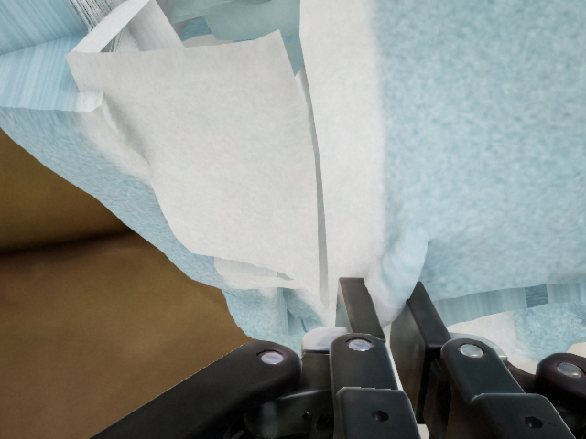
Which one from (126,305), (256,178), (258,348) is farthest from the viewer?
(126,305)

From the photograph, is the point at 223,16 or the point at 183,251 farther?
the point at 183,251

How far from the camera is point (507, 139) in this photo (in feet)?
0.52

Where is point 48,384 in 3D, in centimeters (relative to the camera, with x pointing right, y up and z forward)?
(-24.6, -16.6, 61.0)

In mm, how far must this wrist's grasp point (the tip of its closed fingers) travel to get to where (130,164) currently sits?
94

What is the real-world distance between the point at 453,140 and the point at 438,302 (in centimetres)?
7.4

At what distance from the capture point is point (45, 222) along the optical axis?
2.663ft

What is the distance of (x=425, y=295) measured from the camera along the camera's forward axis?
0.16m

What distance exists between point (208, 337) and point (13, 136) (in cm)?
45.2

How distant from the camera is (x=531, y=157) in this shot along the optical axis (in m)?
0.16

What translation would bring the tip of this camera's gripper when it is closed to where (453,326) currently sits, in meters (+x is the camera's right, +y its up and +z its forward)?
(0.057, -0.028, 0.135)

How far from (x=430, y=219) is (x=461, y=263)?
1.9 centimetres

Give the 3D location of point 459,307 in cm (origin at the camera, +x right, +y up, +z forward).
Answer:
(5.9, -3.1, 21.4)

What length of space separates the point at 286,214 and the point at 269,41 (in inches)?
2.29

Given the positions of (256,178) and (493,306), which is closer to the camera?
(256,178)

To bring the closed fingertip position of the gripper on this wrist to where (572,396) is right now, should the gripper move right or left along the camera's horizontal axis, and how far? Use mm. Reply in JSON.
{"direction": "right", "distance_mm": 30}

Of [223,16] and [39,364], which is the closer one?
[223,16]

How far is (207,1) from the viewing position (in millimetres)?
203

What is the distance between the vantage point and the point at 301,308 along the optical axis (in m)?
0.33

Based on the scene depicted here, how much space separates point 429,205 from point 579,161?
3.9 cm

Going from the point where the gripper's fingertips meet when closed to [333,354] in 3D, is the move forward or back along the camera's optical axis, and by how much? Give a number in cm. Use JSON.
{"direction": "back", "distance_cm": 5.1}

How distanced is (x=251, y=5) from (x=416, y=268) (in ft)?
0.34

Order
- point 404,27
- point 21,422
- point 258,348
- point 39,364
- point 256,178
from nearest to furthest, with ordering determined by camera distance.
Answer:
point 258,348 → point 404,27 → point 256,178 → point 21,422 → point 39,364

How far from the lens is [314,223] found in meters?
0.19

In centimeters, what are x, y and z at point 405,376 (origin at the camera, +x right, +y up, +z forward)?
(2.8, -3.9, 15.3)

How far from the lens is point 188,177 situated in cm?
20.6

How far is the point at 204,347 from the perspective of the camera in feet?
2.05
